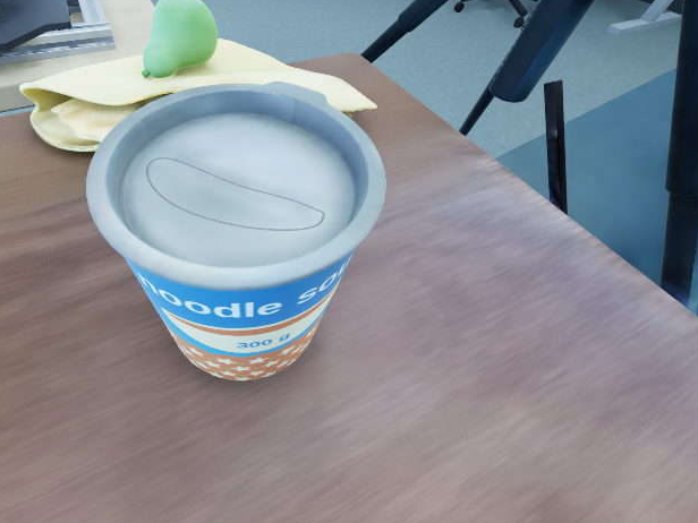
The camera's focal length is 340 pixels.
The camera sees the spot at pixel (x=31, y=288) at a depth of 0.114 m.
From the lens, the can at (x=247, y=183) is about 0.077 m away.
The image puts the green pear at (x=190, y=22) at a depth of 0.164 m.
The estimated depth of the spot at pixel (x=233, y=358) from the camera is 0.095 m.
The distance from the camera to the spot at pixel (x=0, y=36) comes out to 0.190 m.
